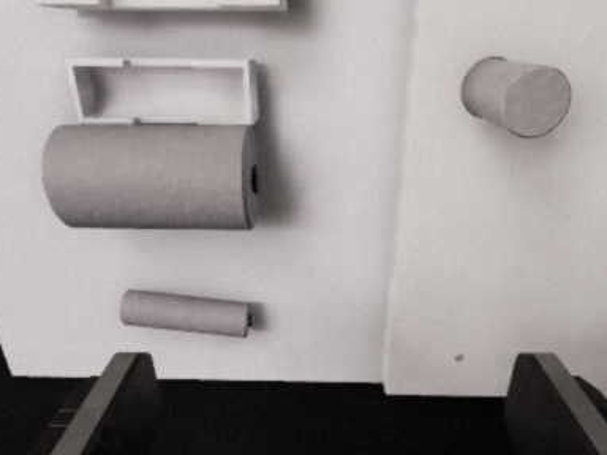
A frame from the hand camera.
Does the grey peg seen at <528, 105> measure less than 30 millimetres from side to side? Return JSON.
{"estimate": true}

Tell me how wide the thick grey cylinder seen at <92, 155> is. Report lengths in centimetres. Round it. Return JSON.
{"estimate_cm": 3}

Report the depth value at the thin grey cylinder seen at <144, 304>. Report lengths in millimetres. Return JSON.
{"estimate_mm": 180}

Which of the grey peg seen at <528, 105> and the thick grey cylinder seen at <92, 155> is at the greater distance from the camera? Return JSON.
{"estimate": "thick grey cylinder"}

